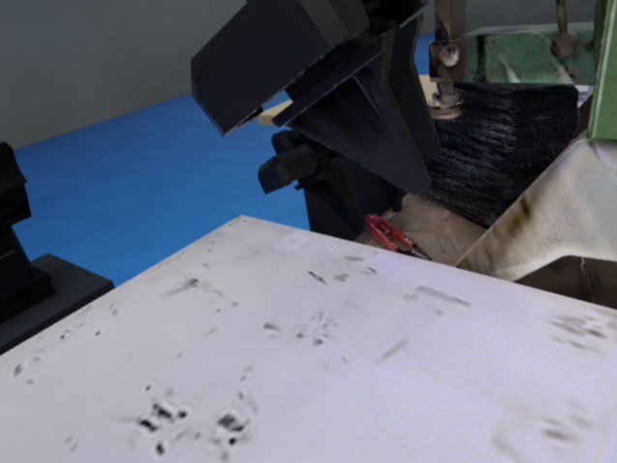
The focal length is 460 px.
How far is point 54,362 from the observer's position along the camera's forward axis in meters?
0.302

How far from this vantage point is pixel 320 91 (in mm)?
183

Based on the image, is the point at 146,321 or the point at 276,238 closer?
the point at 146,321

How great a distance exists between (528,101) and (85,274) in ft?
1.575

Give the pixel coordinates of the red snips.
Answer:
(376, 222)

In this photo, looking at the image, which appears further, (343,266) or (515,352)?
(343,266)

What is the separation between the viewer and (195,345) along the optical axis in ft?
0.961

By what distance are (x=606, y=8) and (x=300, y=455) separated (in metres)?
0.279

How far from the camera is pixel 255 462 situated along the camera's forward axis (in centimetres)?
21.4

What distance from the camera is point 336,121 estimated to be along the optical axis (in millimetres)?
207

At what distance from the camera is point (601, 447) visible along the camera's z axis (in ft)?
0.626

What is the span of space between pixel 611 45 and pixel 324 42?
0.196 meters

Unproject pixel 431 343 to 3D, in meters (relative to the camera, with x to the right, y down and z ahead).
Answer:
(0.071, 0.065, 0.260)

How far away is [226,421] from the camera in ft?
0.780

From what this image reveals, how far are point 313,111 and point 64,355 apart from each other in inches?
9.17

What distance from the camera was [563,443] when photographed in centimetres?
19.5

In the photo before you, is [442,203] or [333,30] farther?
[442,203]

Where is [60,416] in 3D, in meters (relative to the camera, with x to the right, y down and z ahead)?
(-0.137, 0.102, 0.260)
